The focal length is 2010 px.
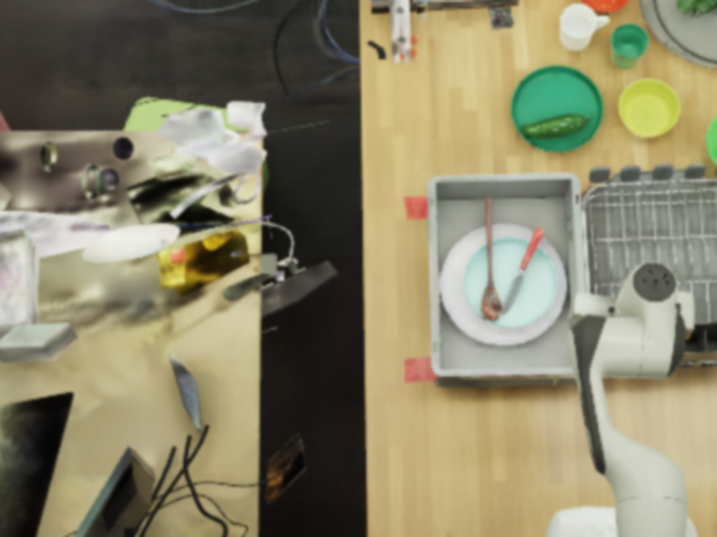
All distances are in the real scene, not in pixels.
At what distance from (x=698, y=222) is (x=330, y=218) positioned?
1116 millimetres

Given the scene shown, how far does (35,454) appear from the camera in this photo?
3883 millimetres

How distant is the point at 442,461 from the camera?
387.6cm

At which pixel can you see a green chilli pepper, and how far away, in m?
(541, 131), 4.014 m

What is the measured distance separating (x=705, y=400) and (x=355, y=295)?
1.108 m

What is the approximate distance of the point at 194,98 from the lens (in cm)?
489.8

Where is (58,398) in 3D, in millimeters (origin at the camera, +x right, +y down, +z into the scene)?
(-586, 254, 3912)

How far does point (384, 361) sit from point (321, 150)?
1.042 m

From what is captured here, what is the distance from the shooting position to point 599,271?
3.938 m

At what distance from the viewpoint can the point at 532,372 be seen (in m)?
3.795

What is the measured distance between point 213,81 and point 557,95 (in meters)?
1.134

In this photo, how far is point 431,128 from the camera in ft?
13.322

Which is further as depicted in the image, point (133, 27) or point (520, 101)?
point (133, 27)

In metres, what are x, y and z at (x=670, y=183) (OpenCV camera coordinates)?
(0.614, -0.167, 3.991)

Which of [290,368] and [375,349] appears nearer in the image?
[375,349]

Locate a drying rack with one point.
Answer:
[632,175]

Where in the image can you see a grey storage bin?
[456,197]

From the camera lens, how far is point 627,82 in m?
4.076

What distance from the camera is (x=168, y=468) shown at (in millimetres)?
3859

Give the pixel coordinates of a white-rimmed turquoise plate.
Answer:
[543, 271]
